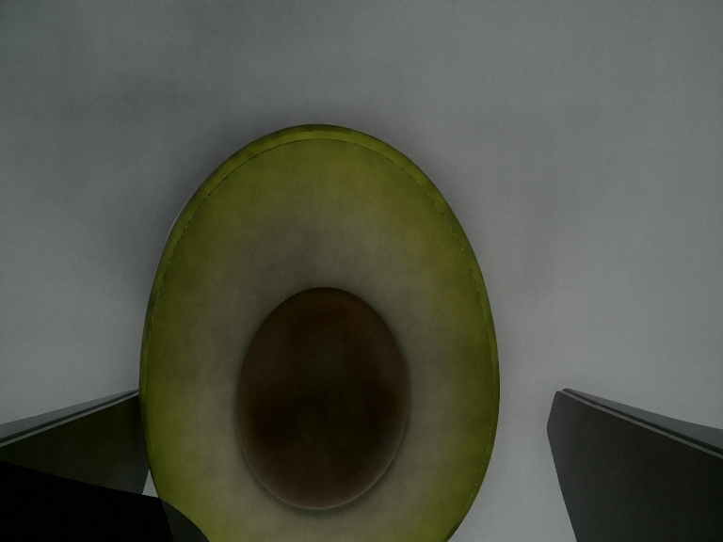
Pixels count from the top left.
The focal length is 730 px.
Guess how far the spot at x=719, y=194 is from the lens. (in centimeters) 16 centimeters.
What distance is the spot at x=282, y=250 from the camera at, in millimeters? 120 millimeters.
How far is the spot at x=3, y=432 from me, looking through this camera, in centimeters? 9 centimeters.
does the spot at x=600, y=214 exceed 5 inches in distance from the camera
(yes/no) Yes.
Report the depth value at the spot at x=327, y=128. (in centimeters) 12 centimeters.
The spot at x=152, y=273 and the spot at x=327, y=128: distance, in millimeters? 60 millimeters.
